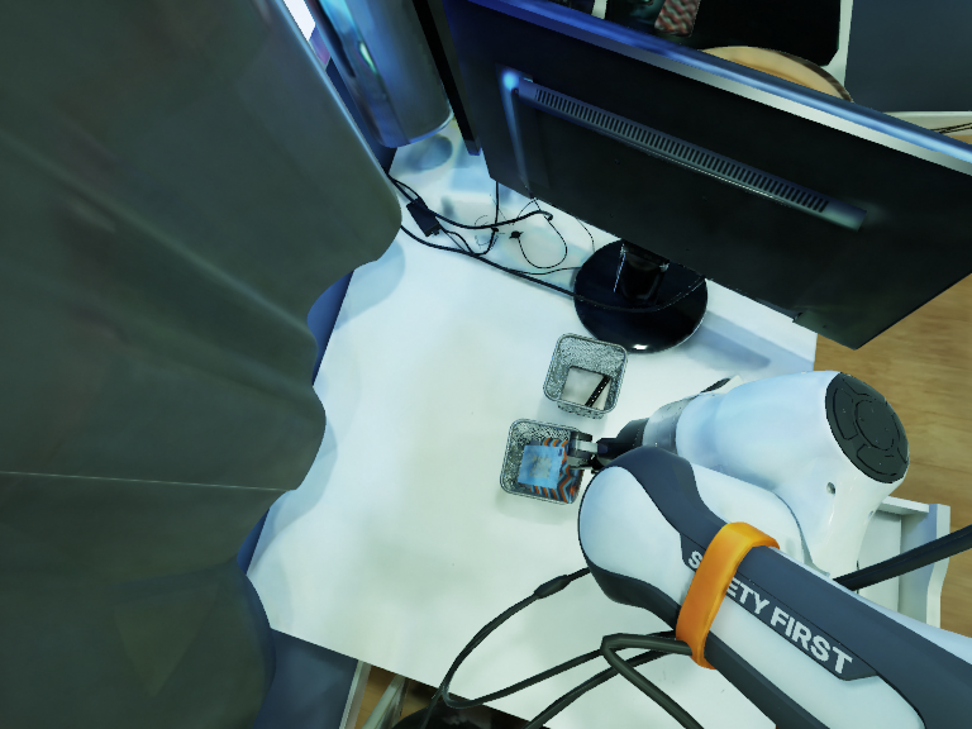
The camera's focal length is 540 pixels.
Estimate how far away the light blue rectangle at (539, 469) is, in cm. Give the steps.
Physical size ≈ 5.5 cm
Edge pixels: (536, 485), (544, 445)
Apparent size = √((544 - 536)² + (485 - 445)²) = 41 px
Distance from the camera = focal length × physical size / apparent size = 540 × 5.5 / 41 = 72.4 cm
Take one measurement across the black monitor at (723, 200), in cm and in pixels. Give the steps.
Physical size ≈ 54.8 cm
Edge pixels: (473, 118), (963, 279)
Apparent size = √((963 - 473)² + (279 - 118)²) = 516 px
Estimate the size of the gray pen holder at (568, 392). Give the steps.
Physical size ≈ 9.8 cm
Edge pixels: (549, 366), (621, 385)
Apparent size = √((621 - 549)² + (385 - 366)²) = 74 px
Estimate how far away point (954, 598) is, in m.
1.272
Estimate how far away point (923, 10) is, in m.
1.295
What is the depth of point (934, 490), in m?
1.345
